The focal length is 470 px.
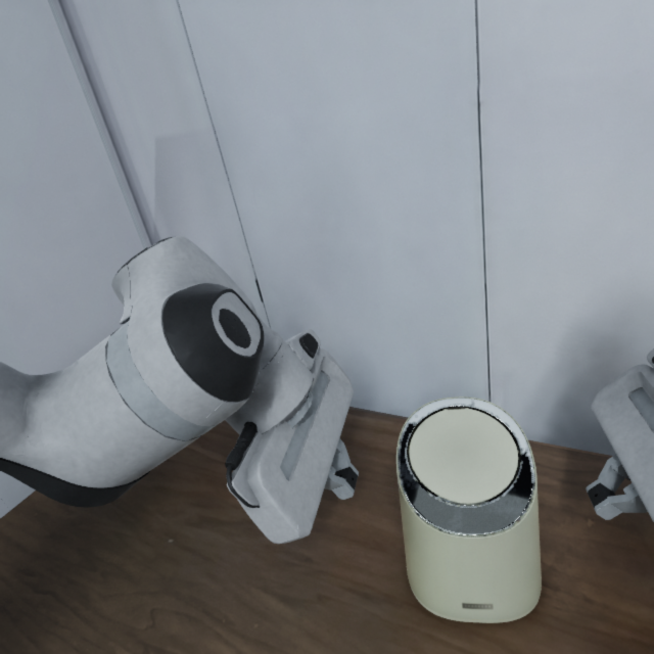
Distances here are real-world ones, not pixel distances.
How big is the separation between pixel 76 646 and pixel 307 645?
0.828 feet

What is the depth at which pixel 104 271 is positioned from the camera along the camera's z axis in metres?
0.815

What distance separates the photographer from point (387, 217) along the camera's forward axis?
0.668 metres

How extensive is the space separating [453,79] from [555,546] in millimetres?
531

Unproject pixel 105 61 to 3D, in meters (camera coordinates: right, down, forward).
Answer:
(-0.356, -0.427, 0.756)

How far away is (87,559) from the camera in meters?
0.596

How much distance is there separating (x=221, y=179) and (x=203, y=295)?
0.501m

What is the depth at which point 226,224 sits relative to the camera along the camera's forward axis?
804 millimetres

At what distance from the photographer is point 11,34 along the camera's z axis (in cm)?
66.2

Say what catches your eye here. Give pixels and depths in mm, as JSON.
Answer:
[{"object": "cream colored bin", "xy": [471, 573], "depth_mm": 415}]

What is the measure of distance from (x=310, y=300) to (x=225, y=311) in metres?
0.488

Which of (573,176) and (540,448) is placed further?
(540,448)

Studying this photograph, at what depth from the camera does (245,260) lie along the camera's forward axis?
2.709 feet

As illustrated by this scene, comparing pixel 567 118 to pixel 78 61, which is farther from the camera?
pixel 78 61

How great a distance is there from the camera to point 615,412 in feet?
1.538

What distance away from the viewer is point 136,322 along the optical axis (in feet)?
0.991

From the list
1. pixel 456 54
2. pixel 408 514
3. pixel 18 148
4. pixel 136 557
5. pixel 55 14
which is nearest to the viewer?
pixel 408 514

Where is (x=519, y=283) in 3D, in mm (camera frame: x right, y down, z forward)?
(259, -58, 630)
